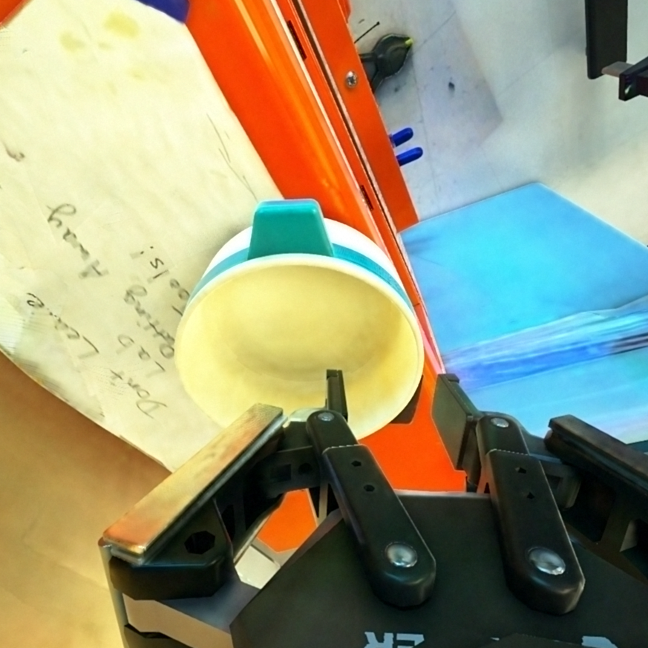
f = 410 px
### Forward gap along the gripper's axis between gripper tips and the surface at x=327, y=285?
0.085 m

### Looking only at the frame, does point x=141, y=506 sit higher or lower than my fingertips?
Lower

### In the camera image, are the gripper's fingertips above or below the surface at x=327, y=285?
Below

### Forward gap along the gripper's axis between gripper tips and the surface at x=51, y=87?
0.057 m

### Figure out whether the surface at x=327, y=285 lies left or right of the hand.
Left

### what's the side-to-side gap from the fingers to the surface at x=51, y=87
Left 0.147 m

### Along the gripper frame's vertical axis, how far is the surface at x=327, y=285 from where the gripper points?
Up 0.027 m

